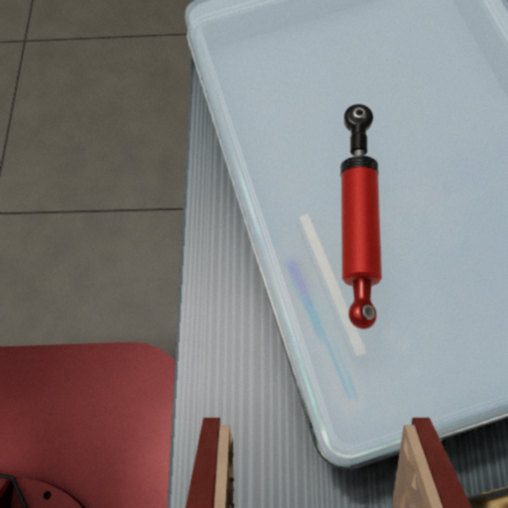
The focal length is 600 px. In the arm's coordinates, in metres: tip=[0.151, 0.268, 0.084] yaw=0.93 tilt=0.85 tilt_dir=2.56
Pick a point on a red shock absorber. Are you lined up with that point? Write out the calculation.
Red shock absorber: pixel (367, 239)
Where the gripper would land if it went straight down: (307, 474)
Gap right in the picture ≈ 0.018 m
Gap up in the picture ≈ 0.062 m
Picture right, in the arm's axes = (cos(yaw), sin(yaw)) = (cos(0.93), sin(0.93)) = (0.598, 0.802)
Picture up, in the arm's axes = (-sin(yaw), cos(yaw)) = (-0.802, 0.598)
Move = gap right × picture right + gap up × picture up = 0.018 × (0.598, 0.802) + 0.062 × (-0.802, 0.598) = (-0.039, 0.052) m
Target = tip + move = (0.151, 0.268) + (-0.039, 0.052) = (0.112, 0.320) m
Length of the move = √((-0.039)² + 0.052²) = 0.065 m
Lined up (within 0.02 m)? 0.065 ≥ 0.02, so no
